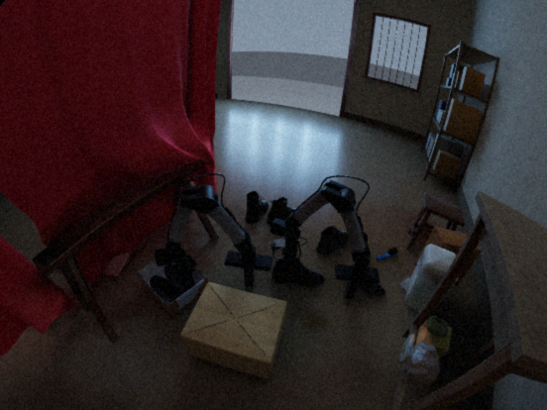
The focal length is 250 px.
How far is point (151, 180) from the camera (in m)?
1.052
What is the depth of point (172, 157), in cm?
99.2
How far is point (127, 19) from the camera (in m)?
0.484
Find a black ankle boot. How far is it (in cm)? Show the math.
Location: (280, 273)
Opposite edges: (272, 269), (321, 275)
Span in pixels = √((321 - 272)² + (275 - 269)²) = 49 px
Actual span ≈ 25.8 cm
Depth = focal length · actual span / span in pixels = 250 · 25.8 / 49 = 131.6 cm
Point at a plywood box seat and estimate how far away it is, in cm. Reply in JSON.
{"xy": [227, 324], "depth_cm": 83.1}
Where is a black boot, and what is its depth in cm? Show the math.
Location: (254, 214)
Opposite edges: (256, 222), (258, 194)
Span in pixels = √((258 - 256)² + (222 - 194)²) = 28 px
Actual span ≈ 18.1 cm
Depth = focal length · actual span / span in pixels = 250 · 18.1 / 28 = 161.6 cm
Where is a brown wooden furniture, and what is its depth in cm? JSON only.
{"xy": [59, 249], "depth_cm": 67.8}
